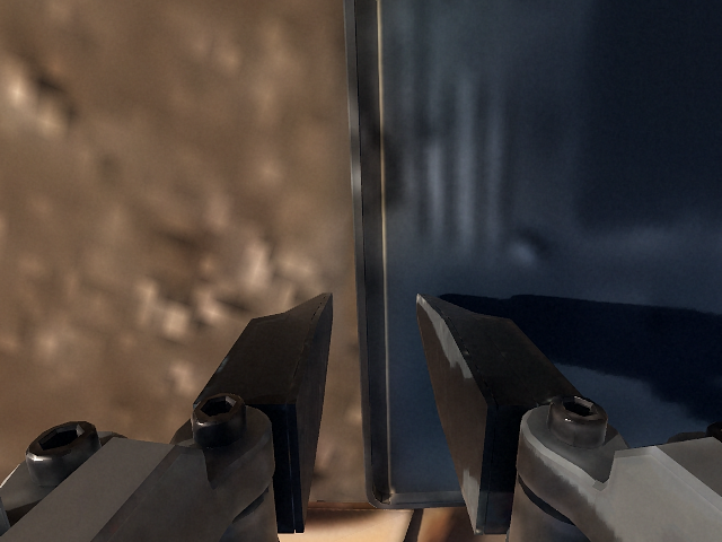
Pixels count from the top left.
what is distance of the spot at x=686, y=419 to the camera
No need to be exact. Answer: About 15 centimetres from the camera.
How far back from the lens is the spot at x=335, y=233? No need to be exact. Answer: About 13 centimetres.
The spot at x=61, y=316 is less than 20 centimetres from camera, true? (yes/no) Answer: yes
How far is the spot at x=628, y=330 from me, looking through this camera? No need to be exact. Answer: Roughly 14 centimetres from the viewpoint.
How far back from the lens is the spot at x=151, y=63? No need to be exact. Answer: 11 centimetres, roughly.
